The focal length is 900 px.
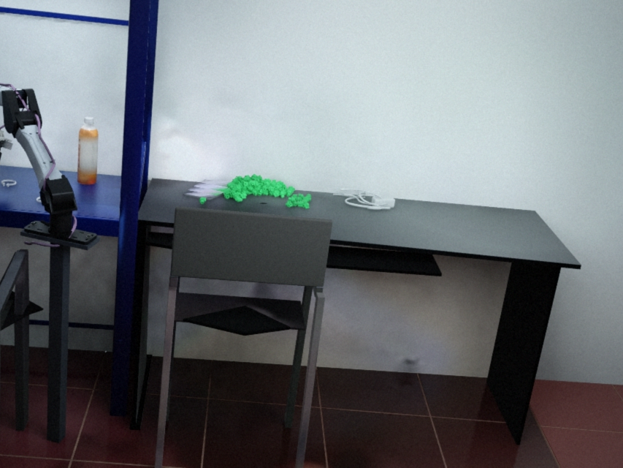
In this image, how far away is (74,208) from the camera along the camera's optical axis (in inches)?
100.93

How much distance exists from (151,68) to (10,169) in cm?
59.6

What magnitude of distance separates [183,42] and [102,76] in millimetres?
293

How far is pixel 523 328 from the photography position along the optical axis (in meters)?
3.156

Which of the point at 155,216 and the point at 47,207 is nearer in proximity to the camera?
the point at 47,207

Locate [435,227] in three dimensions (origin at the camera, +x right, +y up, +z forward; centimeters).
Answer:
(41.4, 2.1, 300.5)

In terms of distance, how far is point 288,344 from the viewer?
3.410m

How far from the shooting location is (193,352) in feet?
11.108

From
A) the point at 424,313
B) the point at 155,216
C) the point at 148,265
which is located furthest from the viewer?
the point at 424,313

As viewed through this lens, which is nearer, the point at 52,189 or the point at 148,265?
the point at 52,189

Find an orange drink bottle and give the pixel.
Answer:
(88, 132)

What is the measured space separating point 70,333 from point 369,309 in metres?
1.116

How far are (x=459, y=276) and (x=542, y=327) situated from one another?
1.514 feet

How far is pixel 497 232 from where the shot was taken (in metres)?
3.035

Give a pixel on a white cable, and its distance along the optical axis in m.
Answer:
(385, 204), 3.114 m

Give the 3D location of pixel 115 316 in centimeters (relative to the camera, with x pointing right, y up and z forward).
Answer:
(-62.2, -26.3, 285.5)

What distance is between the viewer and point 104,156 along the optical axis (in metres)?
3.077

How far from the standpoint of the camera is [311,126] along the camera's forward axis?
310.1cm

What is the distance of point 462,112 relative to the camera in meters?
3.131
